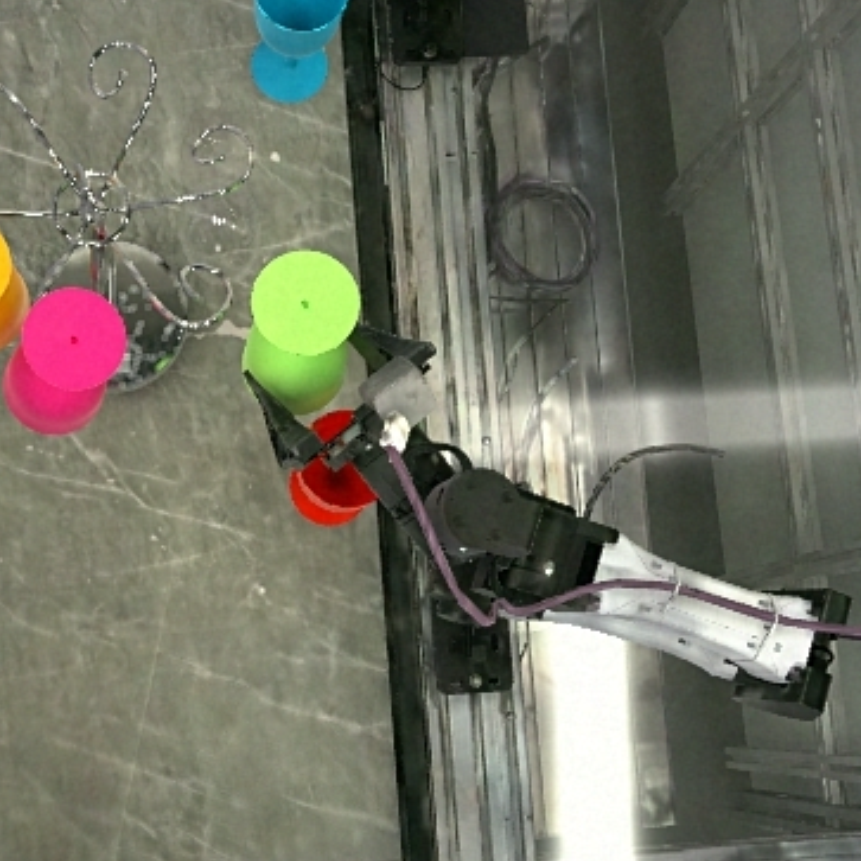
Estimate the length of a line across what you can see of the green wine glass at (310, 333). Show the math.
True span ≈ 6.5 cm
Endpoints: (254, 321), (346, 342)
Span in pixels = √((346 − 254)² + (342 − 321)²) = 94 px
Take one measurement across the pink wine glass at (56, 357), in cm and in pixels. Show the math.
True span ≈ 6.7 cm
Endpoints: (21, 341), (106, 381)
Span in pixels = √((106 − 21)² + (381 − 341)²) = 94 px
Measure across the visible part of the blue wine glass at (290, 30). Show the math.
True span ≈ 6.9 cm
Endpoints: (258, 30), (336, 32)
Span in pixels = √((336 − 258)² + (32 − 30)²) = 78 px
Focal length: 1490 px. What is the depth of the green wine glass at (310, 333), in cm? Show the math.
Distance = focal length × true span ÷ span in pixels = 1490 × 6.5 ÷ 94 = 103.0 cm
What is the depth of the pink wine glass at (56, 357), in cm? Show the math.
Distance = focal length × true span ÷ span in pixels = 1490 × 6.7 ÷ 94 = 106.2 cm
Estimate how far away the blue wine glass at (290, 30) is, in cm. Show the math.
Distance = focal length × true span ÷ span in pixels = 1490 × 6.9 ÷ 78 = 131.8 cm
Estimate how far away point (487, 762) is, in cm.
136.5
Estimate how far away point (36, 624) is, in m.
1.378
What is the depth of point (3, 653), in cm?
137.3
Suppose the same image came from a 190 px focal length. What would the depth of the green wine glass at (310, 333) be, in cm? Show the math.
Distance = focal length × true span ÷ span in pixels = 190 × 6.5 ÷ 94 = 13.1 cm
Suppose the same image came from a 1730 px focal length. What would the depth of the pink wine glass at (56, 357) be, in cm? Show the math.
Distance = focal length × true span ÷ span in pixels = 1730 × 6.7 ÷ 94 = 123.3 cm
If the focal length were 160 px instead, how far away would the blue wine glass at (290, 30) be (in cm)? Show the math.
Distance = focal length × true span ÷ span in pixels = 160 × 6.9 ÷ 78 = 14.2 cm
